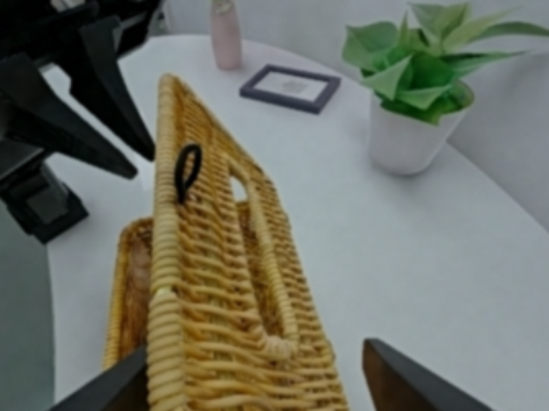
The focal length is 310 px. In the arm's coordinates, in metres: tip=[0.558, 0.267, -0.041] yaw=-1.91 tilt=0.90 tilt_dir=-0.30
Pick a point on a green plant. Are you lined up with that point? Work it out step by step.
Green plant: pixel (408, 112)
Where the gripper would land if lowered straight down: (266, 374)
Gap right in the image ≈ 0.148 m
Gap up in the image ≈ 0.242 m
Image right, in the arm's axes = (cos(yaw), sin(yaw)) = (cos(-1.91), sin(-1.91)) = (-0.333, -0.943)
Image up, in the arm's axes = (-sin(yaw), cos(yaw)) = (0.943, -0.333)
Move = gap right × image right + gap up × image up = 0.148 × (-0.333, -0.943) + 0.242 × (0.943, -0.333) = (0.179, -0.220) m
Goal = tip + move = (0.558, 0.267) + (0.179, -0.220) = (0.737, 0.047) m
Length of the move = √(0.179² + (-0.220)²) = 0.284 m
Lined up (within 0.02 m)? 0.284 ≥ 0.02, so no
